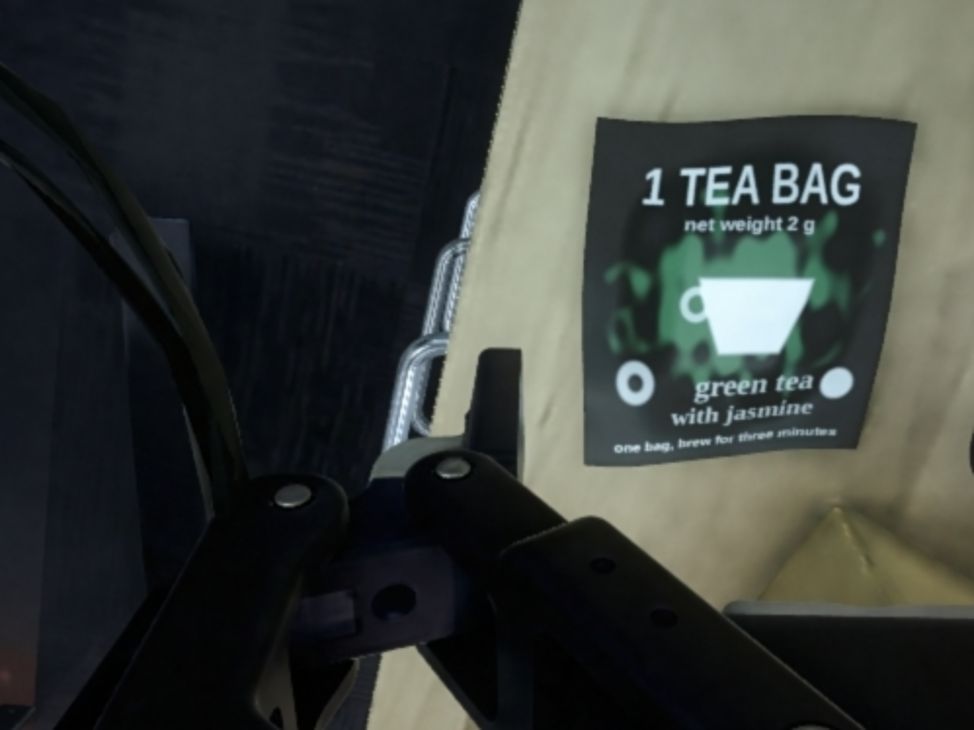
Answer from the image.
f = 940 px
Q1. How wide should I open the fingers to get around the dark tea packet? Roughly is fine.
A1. About 0.06 m, judging by the image.

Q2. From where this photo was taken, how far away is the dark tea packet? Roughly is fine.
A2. Somewhere near 0.19 m.

